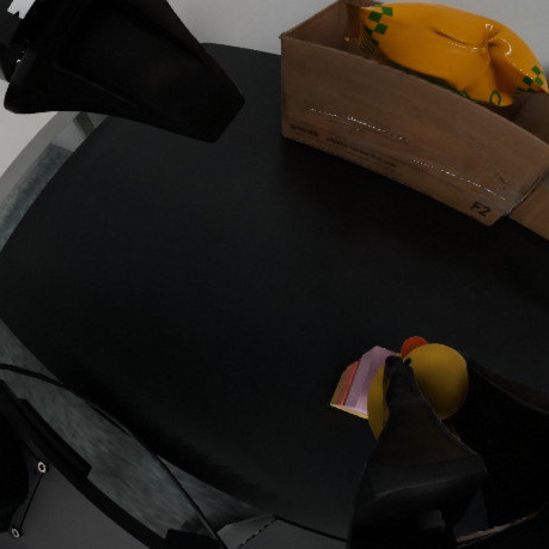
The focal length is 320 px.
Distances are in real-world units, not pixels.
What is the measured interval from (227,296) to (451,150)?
272 millimetres

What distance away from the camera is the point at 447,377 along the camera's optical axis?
0.289ft

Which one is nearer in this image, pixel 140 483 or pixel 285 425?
pixel 285 425

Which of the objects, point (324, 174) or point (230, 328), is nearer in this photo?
point (230, 328)

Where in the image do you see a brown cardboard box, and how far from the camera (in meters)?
(355, 126), 0.317 meters

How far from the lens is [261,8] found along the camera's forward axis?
0.416 metres

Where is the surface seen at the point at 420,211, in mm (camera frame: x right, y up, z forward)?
(172, 76, 348)

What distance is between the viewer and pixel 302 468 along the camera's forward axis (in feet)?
0.817

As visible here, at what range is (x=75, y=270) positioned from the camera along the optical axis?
33.2 cm

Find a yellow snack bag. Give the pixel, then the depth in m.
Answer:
(407, 42), 0.199 m

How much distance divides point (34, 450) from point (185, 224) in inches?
10.74

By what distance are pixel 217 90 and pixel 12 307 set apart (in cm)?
40.1

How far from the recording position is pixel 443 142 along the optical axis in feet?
0.891

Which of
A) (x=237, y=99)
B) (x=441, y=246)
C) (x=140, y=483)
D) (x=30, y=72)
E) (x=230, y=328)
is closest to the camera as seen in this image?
(x=30, y=72)

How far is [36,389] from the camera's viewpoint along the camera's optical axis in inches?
38.65

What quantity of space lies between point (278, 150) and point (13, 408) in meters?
0.403

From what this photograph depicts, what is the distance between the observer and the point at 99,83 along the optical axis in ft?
0.244

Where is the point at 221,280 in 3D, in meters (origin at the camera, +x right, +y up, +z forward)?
(-0.053, -0.006, 0.321)

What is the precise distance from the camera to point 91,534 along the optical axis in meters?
0.150
